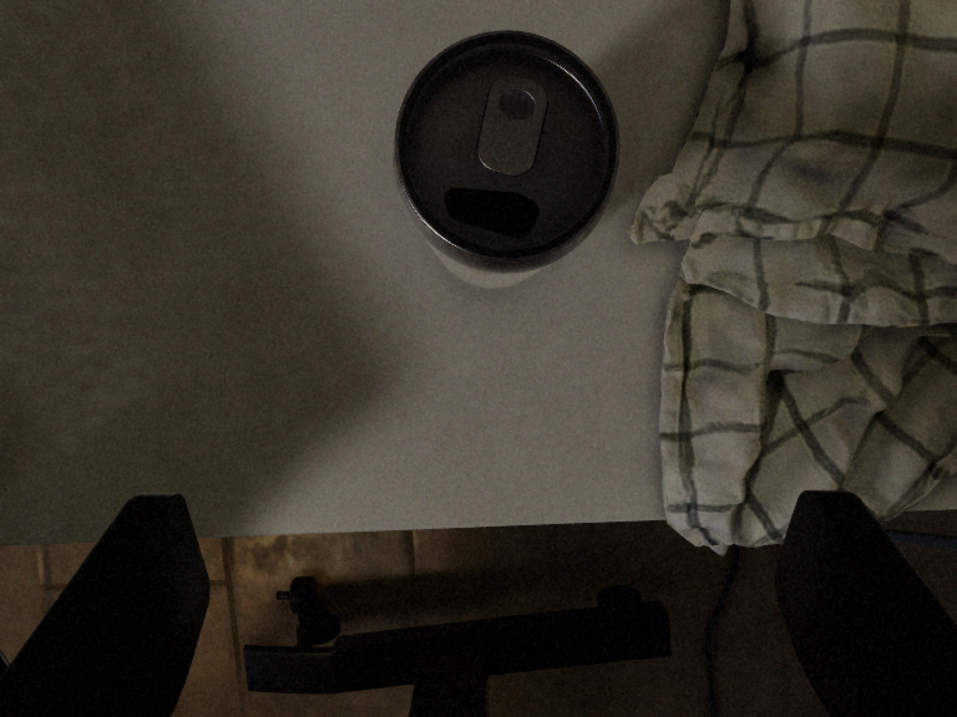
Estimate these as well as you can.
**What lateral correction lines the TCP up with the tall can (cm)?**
Probably 0.3 cm to the right.

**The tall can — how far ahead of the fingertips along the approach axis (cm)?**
About 8.2 cm along the axis.

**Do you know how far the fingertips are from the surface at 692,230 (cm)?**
The gap is 22.6 cm.

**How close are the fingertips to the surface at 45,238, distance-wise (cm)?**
It's 29.8 cm.

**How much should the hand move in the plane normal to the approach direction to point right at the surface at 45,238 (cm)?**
The gripper should go 20.8 cm to the left and 3.3 cm down.

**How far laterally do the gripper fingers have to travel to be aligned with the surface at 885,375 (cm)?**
Around 18.4 cm to the right.

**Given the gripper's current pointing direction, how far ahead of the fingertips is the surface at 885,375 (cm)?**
16.8 cm in the pointing direction.

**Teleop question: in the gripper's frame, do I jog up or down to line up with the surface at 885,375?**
In the end effector's frame, the vertical direction toward the surface at 885,375 is down.

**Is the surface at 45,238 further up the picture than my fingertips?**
Yes.

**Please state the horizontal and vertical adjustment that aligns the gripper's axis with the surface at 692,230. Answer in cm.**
The sideways and vertical offset from the gripper's axis to the surface at 692,230 is 9.6 cm to the right and 2.7 cm down.

